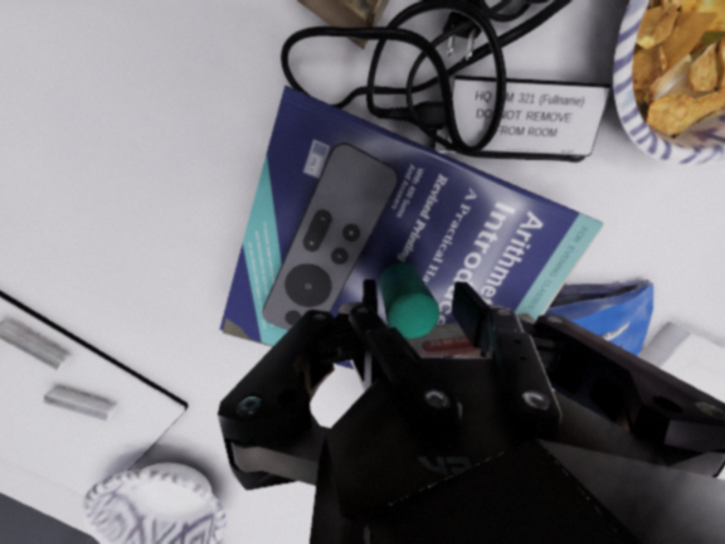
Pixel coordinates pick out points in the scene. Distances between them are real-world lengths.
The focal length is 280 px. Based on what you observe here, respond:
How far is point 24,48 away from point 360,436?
1.077 ft

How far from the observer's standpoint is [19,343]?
0.252m

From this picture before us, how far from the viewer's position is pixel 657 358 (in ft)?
0.923

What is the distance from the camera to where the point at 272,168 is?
0.598ft

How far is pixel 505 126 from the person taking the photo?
19.2 cm

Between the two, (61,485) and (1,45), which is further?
(61,485)

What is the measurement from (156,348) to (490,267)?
0.320m

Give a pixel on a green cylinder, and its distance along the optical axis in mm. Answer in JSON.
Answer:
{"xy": [410, 299], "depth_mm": 156}

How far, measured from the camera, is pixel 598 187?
0.237m

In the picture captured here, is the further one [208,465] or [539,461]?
[208,465]

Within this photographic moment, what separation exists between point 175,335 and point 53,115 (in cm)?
19.7

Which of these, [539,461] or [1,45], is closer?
[539,461]

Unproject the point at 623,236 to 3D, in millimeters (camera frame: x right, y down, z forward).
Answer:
(235, -33, 252)

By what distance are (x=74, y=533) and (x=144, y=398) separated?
1380 millimetres

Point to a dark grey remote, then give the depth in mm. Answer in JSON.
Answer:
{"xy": [359, 187], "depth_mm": 180}

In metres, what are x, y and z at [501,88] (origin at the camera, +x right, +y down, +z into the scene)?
(0.086, -0.114, 0.173)

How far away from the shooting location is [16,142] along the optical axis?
0.213 metres

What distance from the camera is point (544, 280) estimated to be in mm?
215

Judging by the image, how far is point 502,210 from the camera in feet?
0.641
